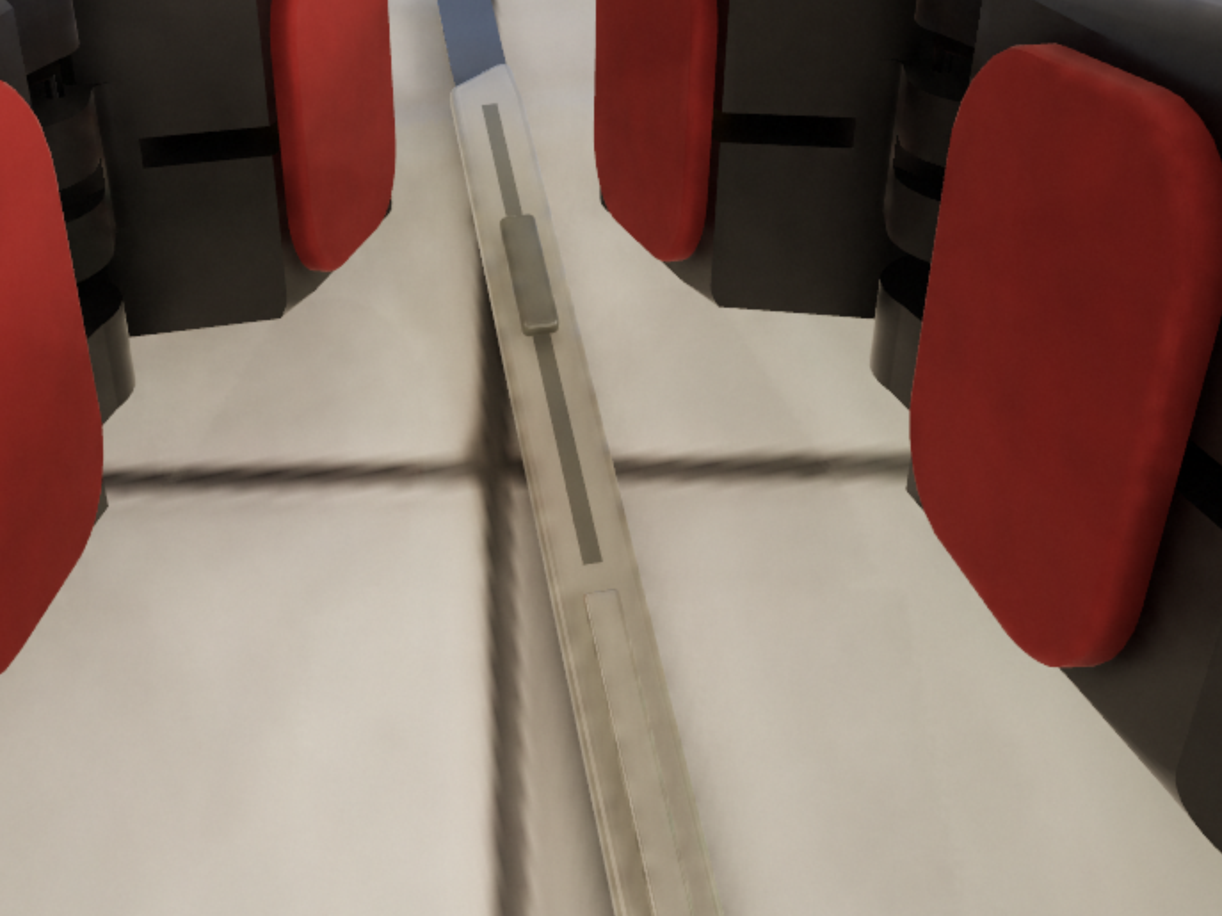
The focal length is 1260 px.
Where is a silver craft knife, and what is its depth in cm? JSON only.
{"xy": [488, 130], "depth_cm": 19.0}
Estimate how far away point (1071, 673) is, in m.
0.076
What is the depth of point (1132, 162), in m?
0.062
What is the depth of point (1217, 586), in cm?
6.2
